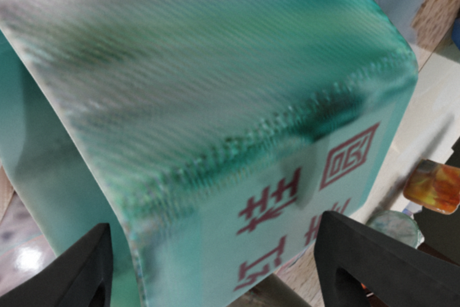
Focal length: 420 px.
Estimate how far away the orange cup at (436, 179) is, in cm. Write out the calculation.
Actual span ≈ 5.9 cm
Edges: (427, 208), (443, 163)
Span in pixels = √((443 − 427)² + (208 − 163)²) = 48 px
Distance from the camera = focal length × actual span / span in pixels = 420 × 5.9 / 48 = 51.6 cm
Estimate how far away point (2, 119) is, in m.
0.15
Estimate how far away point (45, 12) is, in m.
0.08
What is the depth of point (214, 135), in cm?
8.4
